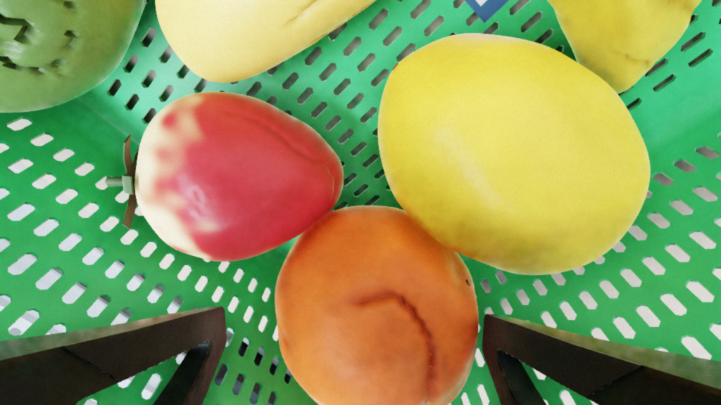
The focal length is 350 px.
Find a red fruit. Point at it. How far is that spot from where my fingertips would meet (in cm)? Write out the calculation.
Where the fingertips would meet: at (353, 327), depth ≈ 11.3 cm
Red fruit: at (286, 175), depth ≈ 9.8 cm
Ahead = object depth - fingertip depth = 9.8 - 11.3 = -1.5 cm
Right of the fingertips ≈ -1.8 cm
Down from the fingertips ≈ -4.8 cm
Distance = √(ahead² + right² + down²) = √((-1.5)² + (-1.8)² + (-4.8)²) = 5.3 cm
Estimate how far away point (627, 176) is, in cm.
8.2
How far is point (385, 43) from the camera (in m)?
0.12
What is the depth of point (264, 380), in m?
0.13
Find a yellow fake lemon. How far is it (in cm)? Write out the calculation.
Pixel: (460, 118)
Opposite edges: (381, 101), (642, 205)
Span in the image = √((642 - 381)² + (205 - 101)²) = 281 px
Actual span ≈ 6.9 cm
Distance from the camera = focal length × actual span / span in the image = 350 × 6.9 / 281 = 8.6 cm
